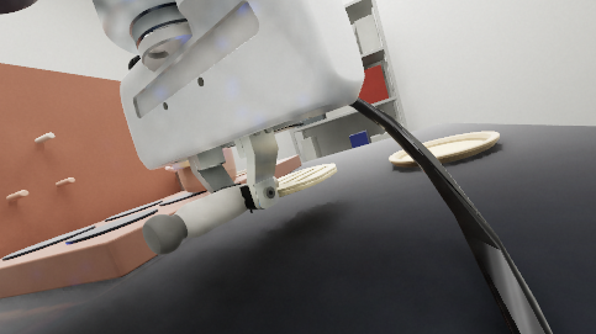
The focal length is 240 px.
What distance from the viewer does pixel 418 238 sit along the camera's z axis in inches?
5.12

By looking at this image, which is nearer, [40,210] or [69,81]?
[40,210]

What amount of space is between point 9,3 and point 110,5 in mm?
114

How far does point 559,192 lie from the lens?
126mm

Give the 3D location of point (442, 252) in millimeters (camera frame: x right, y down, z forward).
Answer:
(72, 42, 111)

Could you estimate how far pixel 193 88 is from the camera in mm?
147

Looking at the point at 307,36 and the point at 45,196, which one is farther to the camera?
the point at 45,196

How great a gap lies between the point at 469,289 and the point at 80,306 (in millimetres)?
268

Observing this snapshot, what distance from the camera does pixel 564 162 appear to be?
0.532 ft

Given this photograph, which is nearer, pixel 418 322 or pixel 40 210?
pixel 418 322

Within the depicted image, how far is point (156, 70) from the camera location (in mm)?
166

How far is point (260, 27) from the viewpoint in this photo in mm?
107

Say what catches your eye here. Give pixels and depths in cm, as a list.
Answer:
- cream plate [444,157]: 24.8 cm

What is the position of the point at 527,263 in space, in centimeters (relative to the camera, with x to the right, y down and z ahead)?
(9.1, 3.8, 8.6)

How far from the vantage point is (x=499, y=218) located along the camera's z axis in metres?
0.12

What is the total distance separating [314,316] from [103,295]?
0.20 metres

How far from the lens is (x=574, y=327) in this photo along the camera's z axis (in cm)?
6.0

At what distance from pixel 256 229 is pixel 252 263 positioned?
77 mm
